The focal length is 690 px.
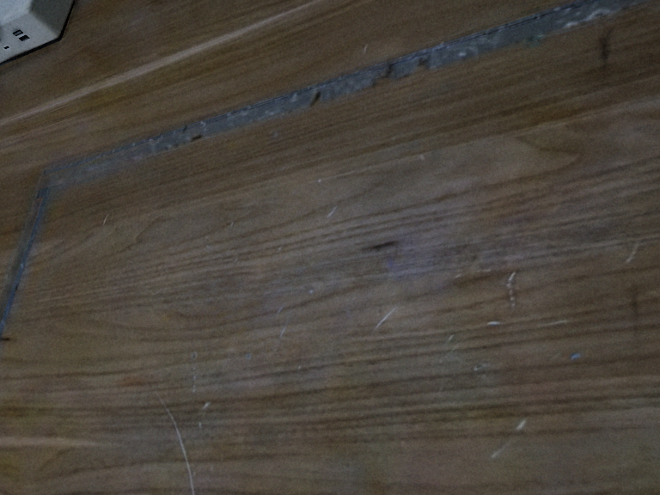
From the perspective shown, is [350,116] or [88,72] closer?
[350,116]

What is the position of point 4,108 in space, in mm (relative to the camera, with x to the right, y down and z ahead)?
(-362, -154, 765)

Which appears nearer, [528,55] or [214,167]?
[528,55]

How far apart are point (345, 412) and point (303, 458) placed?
0.03 metres

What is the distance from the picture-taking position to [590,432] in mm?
308

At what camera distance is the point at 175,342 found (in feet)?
1.53

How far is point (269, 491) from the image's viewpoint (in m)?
0.38

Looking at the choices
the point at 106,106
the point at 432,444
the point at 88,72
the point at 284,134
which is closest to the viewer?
the point at 432,444

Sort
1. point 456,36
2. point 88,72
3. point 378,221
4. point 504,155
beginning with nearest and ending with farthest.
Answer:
1. point 504,155
2. point 378,221
3. point 456,36
4. point 88,72

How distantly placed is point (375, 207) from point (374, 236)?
0.02 m

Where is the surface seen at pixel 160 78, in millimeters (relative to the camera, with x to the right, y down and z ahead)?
(-154, -153, 625)

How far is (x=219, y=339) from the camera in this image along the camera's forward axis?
44.6 centimetres

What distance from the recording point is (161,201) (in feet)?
1.78

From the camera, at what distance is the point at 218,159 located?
1.737 feet

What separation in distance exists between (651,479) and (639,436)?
18 millimetres

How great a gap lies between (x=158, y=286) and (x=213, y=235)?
5.6 cm

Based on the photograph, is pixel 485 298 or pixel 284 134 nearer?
pixel 485 298

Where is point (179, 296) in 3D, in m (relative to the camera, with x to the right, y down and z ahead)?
(-0.106, 0.035, 0.484)

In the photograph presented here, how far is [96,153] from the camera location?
62.4 cm

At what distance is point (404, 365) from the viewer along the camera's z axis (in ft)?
1.21

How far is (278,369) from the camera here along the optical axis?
1.349ft

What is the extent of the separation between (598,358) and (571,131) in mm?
130

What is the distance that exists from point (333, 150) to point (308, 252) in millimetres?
76
